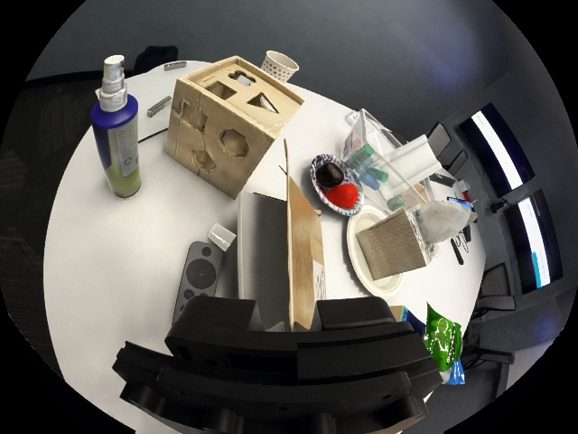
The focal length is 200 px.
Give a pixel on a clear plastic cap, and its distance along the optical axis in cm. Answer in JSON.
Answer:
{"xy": [217, 235], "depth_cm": 25.3}

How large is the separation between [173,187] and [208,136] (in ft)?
0.323

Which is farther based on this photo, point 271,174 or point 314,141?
point 314,141

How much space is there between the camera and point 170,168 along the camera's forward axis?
0.897 ft

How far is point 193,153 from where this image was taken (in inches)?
10.33

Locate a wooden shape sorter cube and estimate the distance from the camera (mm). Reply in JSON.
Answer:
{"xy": [250, 126], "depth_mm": 200}

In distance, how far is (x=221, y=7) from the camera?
0.838 m

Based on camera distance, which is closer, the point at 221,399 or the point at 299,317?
the point at 221,399

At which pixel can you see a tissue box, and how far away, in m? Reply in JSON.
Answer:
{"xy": [397, 245], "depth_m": 0.347}

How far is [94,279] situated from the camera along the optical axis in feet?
0.526

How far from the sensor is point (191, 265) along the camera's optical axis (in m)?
0.233

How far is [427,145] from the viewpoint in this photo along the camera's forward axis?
0.500 metres

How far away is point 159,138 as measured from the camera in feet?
0.917

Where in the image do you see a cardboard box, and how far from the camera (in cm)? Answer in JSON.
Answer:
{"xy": [305, 235], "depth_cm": 24.2}

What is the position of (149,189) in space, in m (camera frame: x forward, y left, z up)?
(0.244, 0.200, 0.039)

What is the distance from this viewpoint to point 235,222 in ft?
0.979

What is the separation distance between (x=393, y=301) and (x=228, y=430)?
498 mm

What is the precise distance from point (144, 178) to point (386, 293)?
495mm

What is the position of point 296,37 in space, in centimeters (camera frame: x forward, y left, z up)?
(122.0, -6.3, 146.3)

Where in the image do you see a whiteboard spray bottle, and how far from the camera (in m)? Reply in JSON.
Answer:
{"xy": [107, 128], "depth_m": 0.118}

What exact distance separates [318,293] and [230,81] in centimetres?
30.3

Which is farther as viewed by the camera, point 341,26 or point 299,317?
point 341,26
